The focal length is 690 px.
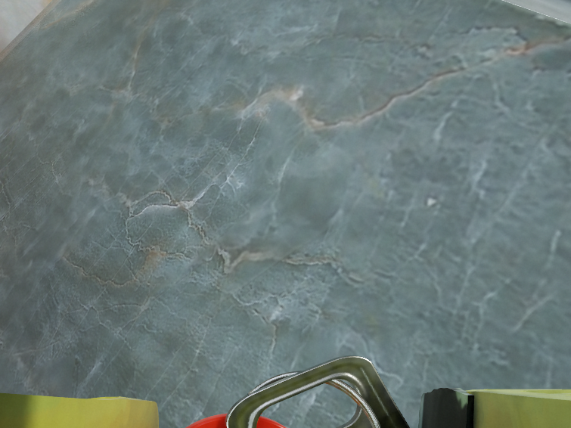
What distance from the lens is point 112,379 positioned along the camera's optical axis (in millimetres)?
262

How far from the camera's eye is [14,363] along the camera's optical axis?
0.998 feet

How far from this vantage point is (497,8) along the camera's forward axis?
25.4 centimetres

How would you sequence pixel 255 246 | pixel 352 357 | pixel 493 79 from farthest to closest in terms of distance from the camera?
pixel 255 246 → pixel 493 79 → pixel 352 357

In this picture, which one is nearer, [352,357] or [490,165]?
[352,357]

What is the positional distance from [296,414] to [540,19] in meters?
0.157

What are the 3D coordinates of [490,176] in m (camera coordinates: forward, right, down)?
(0.215, 0.064, -0.012)

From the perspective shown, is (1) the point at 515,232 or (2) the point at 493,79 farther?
(2) the point at 493,79

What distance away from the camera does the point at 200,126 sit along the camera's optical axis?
325mm

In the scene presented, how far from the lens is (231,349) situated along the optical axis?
23.6 centimetres

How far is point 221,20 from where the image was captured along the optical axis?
37.2 centimetres

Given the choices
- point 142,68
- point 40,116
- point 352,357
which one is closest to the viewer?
point 352,357

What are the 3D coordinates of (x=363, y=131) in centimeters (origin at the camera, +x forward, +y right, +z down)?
(25.9, 2.9, -3.1)

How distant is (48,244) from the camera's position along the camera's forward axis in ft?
1.131

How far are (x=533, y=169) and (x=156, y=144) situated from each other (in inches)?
7.58

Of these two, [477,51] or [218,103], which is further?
[218,103]

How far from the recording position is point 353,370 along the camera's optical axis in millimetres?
93

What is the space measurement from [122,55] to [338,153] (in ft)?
0.706

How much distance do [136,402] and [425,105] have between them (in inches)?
7.54

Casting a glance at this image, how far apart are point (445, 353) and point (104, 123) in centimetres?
25.7

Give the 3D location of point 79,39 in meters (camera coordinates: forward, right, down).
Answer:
(0.476, -0.145, -0.123)

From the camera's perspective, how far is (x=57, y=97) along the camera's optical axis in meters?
0.441

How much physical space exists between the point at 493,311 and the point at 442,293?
0.017 metres
